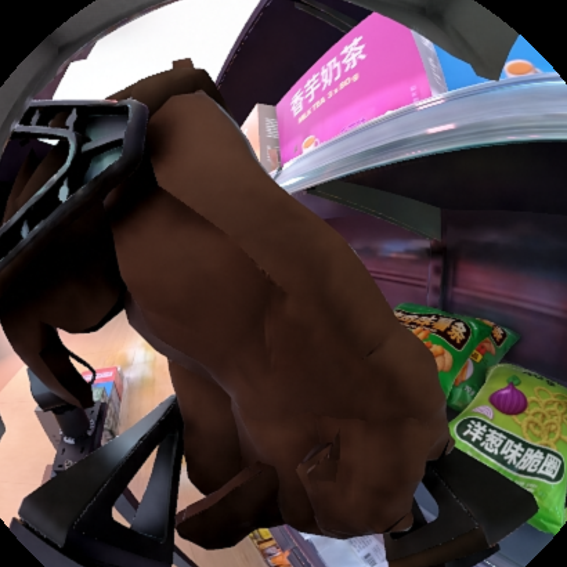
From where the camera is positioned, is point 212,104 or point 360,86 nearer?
point 212,104

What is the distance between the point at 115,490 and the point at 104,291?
0.053 meters

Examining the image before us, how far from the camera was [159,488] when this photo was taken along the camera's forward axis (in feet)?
0.198

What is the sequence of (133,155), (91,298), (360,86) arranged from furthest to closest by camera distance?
1. (360,86)
2. (91,298)
3. (133,155)

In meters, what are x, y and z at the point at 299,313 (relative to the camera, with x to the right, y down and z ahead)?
(0.002, 0.005, 0.038)

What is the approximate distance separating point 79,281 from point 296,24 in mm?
552

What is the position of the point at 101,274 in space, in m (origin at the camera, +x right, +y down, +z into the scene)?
(-0.048, -0.003, 0.053)

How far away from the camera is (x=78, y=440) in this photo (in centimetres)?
24.3

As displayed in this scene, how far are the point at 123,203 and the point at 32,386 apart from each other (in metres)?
0.389

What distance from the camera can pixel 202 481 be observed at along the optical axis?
0.243ft

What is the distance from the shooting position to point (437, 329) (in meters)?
0.248

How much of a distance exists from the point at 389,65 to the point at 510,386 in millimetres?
295

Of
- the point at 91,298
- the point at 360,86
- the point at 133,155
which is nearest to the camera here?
the point at 133,155

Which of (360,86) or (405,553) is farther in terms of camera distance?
(360,86)

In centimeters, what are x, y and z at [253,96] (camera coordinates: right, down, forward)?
(-8.4, -53.9, 56.1)

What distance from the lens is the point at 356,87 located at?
0.165 metres

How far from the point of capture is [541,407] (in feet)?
0.345

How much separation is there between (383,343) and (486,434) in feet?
0.634

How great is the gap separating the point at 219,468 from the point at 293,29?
2.011 feet

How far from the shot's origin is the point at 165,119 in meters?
0.037

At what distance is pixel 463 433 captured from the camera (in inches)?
5.20

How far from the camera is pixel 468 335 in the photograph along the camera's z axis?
237 mm

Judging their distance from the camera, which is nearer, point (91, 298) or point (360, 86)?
point (91, 298)
